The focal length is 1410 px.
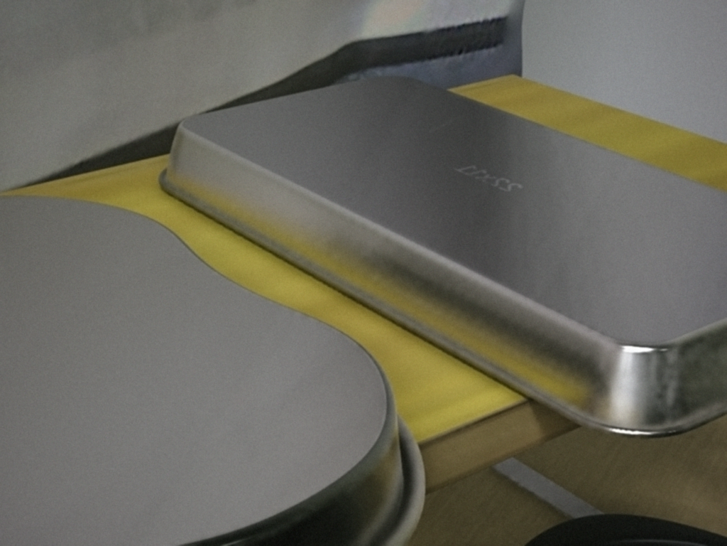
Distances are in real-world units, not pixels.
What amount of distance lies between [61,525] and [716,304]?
163 mm

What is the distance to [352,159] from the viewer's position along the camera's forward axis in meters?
0.420

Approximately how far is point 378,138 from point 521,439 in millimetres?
137

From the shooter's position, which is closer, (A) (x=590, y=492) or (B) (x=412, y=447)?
(B) (x=412, y=447)

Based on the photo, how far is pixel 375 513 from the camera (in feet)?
0.879

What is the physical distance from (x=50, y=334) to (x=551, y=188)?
155 mm

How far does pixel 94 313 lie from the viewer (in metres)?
0.321

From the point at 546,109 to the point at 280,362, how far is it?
0.263m

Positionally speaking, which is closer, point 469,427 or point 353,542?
point 353,542

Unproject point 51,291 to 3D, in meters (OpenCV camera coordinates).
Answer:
(-0.074, 0.004, 0.332)

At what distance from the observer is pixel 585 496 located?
592 mm

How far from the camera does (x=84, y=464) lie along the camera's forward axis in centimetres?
26.2

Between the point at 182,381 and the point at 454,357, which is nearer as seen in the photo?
the point at 182,381

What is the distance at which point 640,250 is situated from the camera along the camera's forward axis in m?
0.358

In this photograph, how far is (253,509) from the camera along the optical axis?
24.9 centimetres

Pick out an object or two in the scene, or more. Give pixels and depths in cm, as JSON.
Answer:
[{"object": "rectangular baking tray", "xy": [412, 233], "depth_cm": 36.8}]

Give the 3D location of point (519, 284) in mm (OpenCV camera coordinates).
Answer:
(38, 3, 340)

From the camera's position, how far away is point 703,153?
48.8cm
